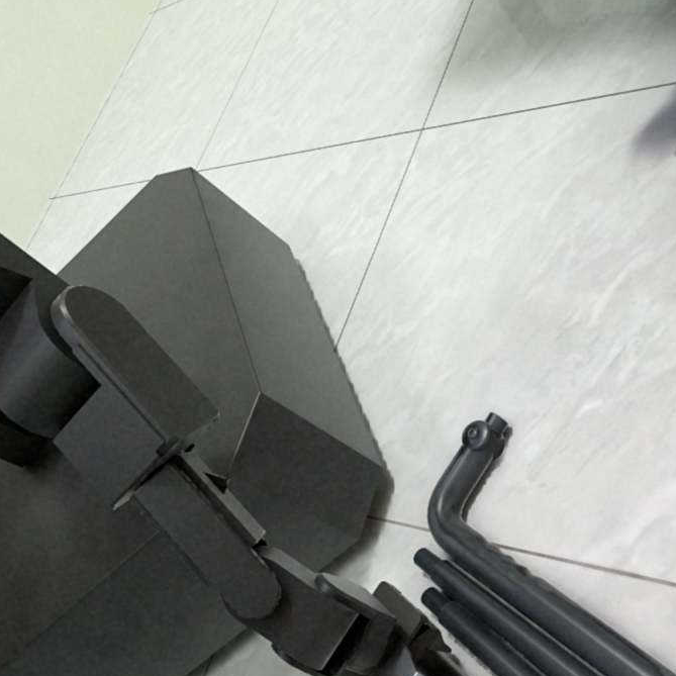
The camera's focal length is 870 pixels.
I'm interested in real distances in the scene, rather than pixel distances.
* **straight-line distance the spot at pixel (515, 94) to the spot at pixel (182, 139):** 88.2 cm
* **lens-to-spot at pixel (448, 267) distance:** 115.8 cm
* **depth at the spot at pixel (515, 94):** 123.9 cm
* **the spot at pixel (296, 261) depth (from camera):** 139.5 cm
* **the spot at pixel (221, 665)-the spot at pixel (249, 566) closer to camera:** The spot at pixel (249, 566)
